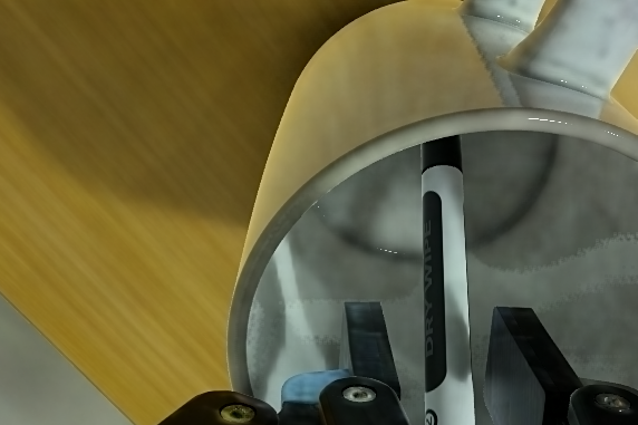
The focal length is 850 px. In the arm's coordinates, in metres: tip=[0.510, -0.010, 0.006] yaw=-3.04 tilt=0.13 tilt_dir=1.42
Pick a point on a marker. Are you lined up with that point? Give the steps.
Marker: at (444, 326)
Spot straight below the gripper: (397, 180)
Gap right in the image ≈ 0.005 m
Gap up in the image ≈ -0.002 m
Image right, in the arm's axes = (cos(yaw), sin(yaw)) = (cos(-3.04), sin(-3.04)) = (-0.995, -0.101)
Image up, in the arm's axes = (-sin(yaw), cos(yaw)) = (0.101, -0.995)
Move = gap right × image right + gap up × image up = 0.005 × (-0.995, -0.101) + (-0.002) × (0.101, -0.995) = (-0.005, 0.001) m
New position = tip + move = (0.510, -0.010) + (-0.005, 0.001) = (0.505, -0.009) m
Distance to move = √((-0.005)² + 0.001²) = 0.005 m
Lined up (within 0.02 m)? 0.005 < 0.02, so yes
